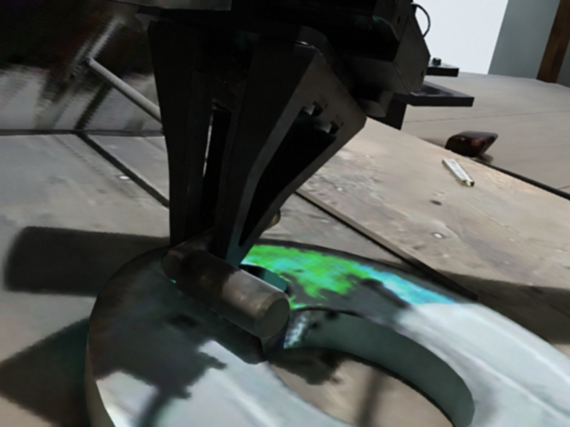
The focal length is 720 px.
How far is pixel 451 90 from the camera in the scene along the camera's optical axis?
2.842 ft

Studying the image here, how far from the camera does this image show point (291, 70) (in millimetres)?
226

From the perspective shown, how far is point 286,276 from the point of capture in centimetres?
28.0

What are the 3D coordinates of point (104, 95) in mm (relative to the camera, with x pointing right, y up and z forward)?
(-117, 77, 464)

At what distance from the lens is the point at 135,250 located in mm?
314

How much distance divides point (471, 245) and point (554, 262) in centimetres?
4.5

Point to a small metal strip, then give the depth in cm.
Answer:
(456, 172), 52.2 cm

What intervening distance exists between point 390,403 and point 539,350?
0.062 m

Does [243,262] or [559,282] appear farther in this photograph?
[559,282]

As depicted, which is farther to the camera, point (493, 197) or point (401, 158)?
point (401, 158)

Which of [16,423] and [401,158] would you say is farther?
[401,158]

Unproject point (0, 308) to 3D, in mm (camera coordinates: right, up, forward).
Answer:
(-100, -33, 251)

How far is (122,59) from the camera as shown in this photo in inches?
18.15

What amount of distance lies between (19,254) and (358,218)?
0.189m

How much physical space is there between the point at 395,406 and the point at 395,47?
0.387 feet

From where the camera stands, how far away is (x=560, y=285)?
0.368 meters

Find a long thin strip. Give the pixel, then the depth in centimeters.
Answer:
(361,228), 38.4 centimeters

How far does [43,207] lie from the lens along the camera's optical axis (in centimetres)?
34.0

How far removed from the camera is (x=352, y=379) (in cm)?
25.0
